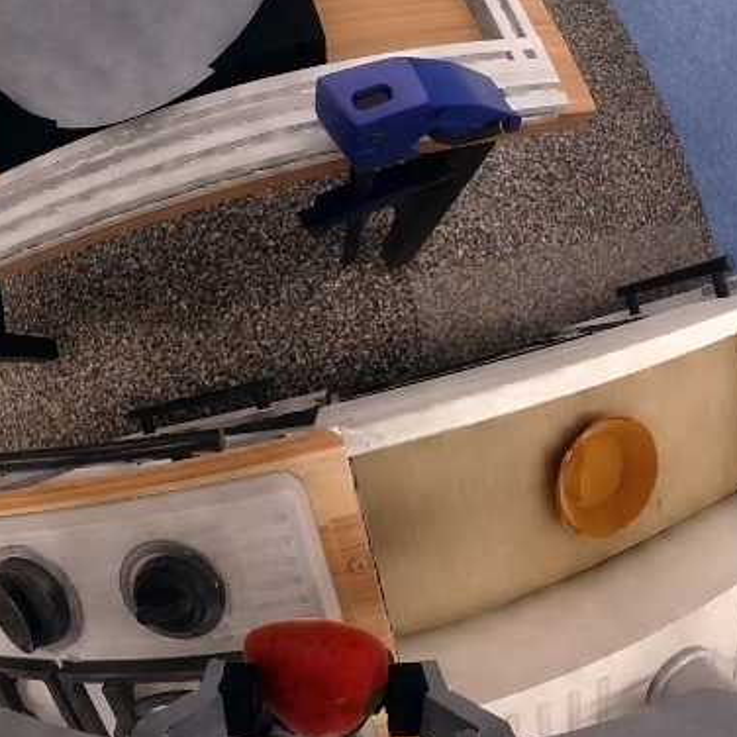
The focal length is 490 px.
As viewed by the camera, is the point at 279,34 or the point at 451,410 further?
the point at 451,410

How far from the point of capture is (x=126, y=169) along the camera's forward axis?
0.174m

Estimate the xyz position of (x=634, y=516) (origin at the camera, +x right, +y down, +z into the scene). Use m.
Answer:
(0.178, 0.100, 0.284)

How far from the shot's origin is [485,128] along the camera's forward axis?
186 mm

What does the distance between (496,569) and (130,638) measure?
0.745 feet

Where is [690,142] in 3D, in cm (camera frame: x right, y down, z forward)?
(61.7, -40.7, 70.8)

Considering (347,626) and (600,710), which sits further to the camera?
(600,710)

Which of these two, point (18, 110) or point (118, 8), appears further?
point (18, 110)

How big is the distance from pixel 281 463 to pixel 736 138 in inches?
34.66

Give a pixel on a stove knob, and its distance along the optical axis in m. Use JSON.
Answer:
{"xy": [173, 600], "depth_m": 0.162}

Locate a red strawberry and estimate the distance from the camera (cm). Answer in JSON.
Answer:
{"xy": [347, 673], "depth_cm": 11.1}

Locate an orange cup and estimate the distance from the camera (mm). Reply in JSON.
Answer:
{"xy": [587, 494], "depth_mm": 304}

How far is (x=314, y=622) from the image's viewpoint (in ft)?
0.423

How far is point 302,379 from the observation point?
72.5 centimetres

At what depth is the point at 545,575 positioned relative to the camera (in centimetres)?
30.6

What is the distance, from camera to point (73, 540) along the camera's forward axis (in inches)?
7.09

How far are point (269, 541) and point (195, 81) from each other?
0.192 m

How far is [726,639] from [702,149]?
2.716 feet

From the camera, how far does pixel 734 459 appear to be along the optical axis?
323mm

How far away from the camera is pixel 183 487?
7.70 inches
